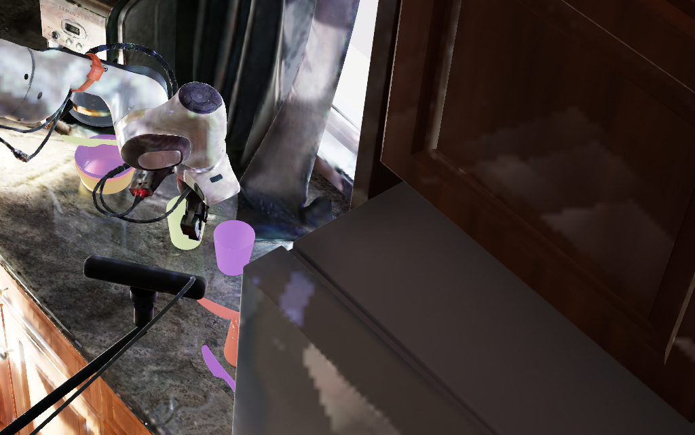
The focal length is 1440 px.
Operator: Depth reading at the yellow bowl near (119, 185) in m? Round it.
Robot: 2.8
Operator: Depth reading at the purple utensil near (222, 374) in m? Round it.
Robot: 2.5
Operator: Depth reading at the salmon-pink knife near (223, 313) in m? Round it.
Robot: 2.5
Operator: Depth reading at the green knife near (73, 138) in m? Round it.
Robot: 2.8
